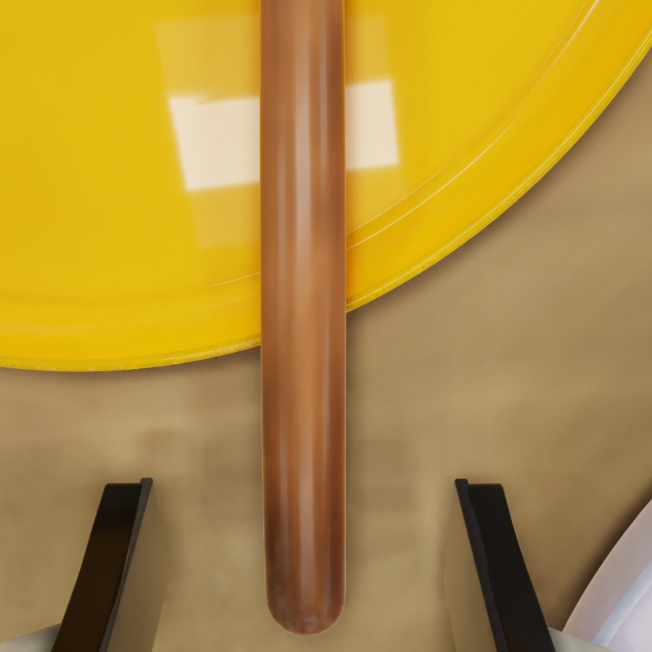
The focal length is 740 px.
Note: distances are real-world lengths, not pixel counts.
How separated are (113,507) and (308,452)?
0.028 meters

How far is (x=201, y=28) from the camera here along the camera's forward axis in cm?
9.9

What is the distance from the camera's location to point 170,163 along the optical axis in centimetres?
10.5

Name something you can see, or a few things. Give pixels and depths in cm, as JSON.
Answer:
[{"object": "brown wooden spoon", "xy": [295, 174], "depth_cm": 9.0}]

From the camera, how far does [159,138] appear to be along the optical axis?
0.104 m

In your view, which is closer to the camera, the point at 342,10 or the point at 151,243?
the point at 342,10

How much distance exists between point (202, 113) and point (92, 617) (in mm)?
67

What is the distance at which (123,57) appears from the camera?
100 mm

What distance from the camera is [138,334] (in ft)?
0.357

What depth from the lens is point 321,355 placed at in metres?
0.097

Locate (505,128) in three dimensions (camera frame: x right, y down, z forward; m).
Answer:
(0.025, -0.027, 0.102)

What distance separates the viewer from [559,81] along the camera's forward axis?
0.100 metres

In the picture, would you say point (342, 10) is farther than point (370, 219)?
No

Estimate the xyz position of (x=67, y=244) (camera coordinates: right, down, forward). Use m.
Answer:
(-0.038, -0.012, 0.109)

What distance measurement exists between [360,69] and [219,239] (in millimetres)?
31

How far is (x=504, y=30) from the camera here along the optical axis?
99mm

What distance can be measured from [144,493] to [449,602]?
0.049 m
